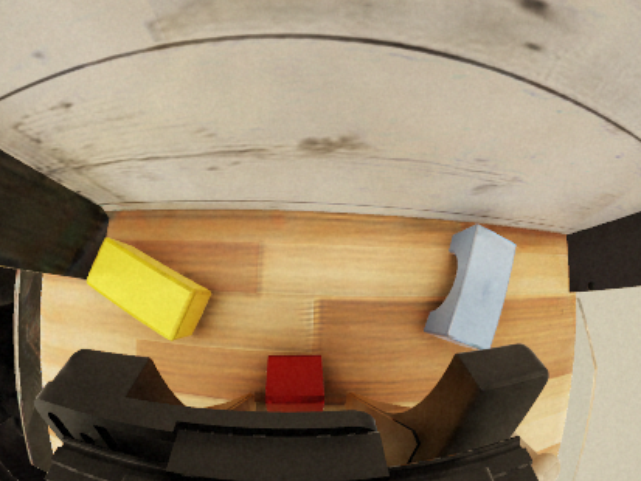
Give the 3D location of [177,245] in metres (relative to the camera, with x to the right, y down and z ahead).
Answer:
(-0.081, 0.003, 0.160)

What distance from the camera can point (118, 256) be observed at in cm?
12.7

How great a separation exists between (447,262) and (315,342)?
0.09m

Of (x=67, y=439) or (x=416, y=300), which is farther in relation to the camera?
(x=416, y=300)

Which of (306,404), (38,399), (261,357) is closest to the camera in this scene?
(38,399)

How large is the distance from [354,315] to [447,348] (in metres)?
0.06

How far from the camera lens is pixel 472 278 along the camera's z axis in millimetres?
139

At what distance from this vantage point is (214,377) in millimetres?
147

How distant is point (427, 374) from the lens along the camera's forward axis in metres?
0.16

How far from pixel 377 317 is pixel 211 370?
96mm

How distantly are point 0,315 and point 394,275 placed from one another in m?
0.38

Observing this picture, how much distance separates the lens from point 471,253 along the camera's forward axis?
142mm

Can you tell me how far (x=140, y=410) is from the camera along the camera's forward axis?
34 millimetres

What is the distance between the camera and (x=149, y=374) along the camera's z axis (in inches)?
1.82

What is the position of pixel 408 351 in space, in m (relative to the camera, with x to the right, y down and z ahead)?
(0.051, 0.062, 0.158)

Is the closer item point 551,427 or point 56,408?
point 56,408

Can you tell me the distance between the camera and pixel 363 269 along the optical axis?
166 mm
